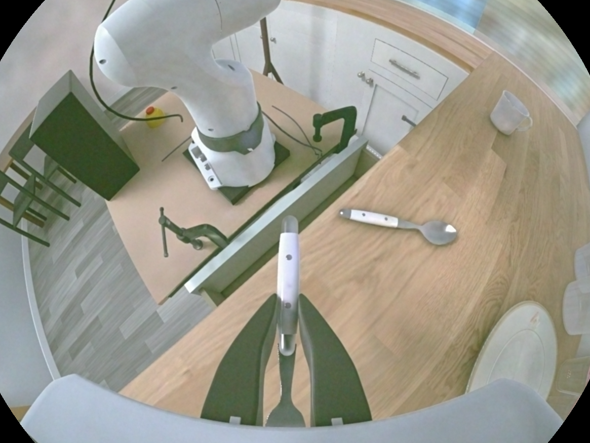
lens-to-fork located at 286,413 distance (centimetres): 11.1
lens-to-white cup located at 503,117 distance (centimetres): 34.1
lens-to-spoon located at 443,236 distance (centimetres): 27.1
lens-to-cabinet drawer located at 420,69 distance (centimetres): 66.8
